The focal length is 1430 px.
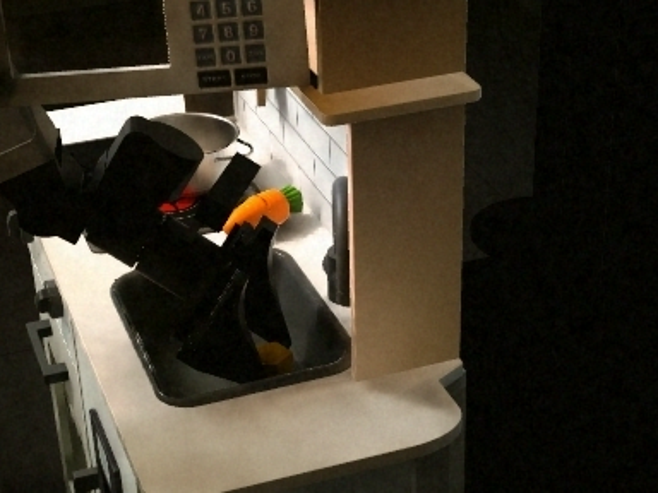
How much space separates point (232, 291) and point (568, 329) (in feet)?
3.924

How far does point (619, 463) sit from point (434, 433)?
928 mm

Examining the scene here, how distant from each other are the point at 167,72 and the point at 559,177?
1.535 meters

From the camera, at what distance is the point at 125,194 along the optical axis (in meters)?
1.206

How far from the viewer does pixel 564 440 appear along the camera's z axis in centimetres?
203.7

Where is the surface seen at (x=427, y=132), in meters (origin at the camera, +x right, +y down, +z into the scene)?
(0.076, -0.088, 1.111)

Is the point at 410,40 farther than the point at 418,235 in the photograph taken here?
No

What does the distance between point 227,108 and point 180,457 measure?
2.228ft

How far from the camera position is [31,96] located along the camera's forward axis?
1.077 metres

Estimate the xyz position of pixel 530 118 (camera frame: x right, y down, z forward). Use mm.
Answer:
(432, -274, 3072)

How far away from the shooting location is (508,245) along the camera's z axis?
2.545 meters

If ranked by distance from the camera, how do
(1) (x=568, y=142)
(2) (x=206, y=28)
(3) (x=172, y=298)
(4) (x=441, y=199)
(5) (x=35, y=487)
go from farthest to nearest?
(1) (x=568, y=142)
(5) (x=35, y=487)
(3) (x=172, y=298)
(4) (x=441, y=199)
(2) (x=206, y=28)

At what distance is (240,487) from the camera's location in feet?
3.535

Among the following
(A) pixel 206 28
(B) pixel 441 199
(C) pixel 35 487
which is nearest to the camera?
(A) pixel 206 28

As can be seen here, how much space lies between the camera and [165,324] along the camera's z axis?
4.548 ft

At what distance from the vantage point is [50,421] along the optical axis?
213.1 centimetres

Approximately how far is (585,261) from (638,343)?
27.5 cm

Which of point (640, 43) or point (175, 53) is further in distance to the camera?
point (640, 43)

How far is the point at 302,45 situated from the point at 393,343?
0.275m

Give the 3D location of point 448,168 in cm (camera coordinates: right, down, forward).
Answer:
(9.4, -6.2, 113.3)

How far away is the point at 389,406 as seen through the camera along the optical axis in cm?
116.4

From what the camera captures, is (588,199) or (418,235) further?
(588,199)

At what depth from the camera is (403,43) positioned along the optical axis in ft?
3.500
